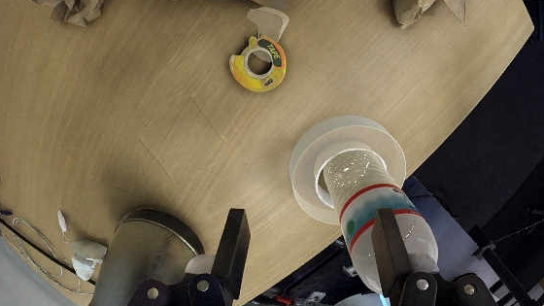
(1) Find the offset of the small yellow tape roll at [264, 24] from the fingertip point, expressed in the gripper frame. (in cm)
Solution: Go 4.0 cm to the left, 8.5 cm up and 14.9 cm forward.
(2) In the wrist camera, up or down from the end effector centerline, how far is the crumpled tissues at [95, 252], in cm?
Solution: It's 21.0 cm down.
(3) I need the distance from the fingertips to the large white ring at [374, 140]. (in cm)
Solution: It's 15.3 cm.
(4) how far should the hand go to the side and up or down to be in front of point [494, 44]
(in cm)
Solution: The offset is 25.0 cm to the right and 8.6 cm up.
(5) How far is it, along the gripper's heading, from the fingertips to the crumpled tissues at [95, 252], in cm?
Solution: Close to 7.9 cm.
(6) Which way, and how far, should the hand shift sideways to be centered on the crumpled tissues at [95, 252], in cm?
Solution: For the crumpled tissues at [95, 252]: 35.6 cm to the left.
(7) How deep is point [494, 44] relative to the fingertips, in the gripper's pointing direction, in cm?
Solution: I'd say 19.6 cm.
